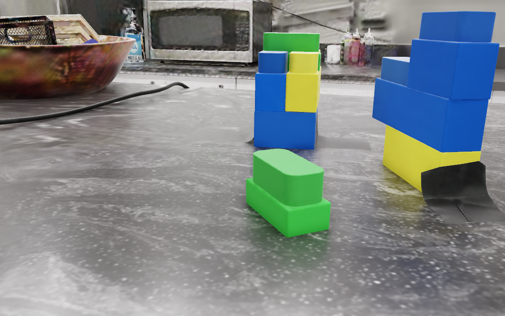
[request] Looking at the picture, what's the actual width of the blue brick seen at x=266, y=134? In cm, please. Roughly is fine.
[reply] ~4 centimetres
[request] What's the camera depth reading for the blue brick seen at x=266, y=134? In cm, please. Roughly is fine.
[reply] ~48 centimetres
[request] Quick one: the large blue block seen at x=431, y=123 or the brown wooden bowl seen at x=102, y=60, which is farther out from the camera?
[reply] the brown wooden bowl
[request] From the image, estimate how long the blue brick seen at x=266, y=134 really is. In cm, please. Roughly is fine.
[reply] ~7 centimetres
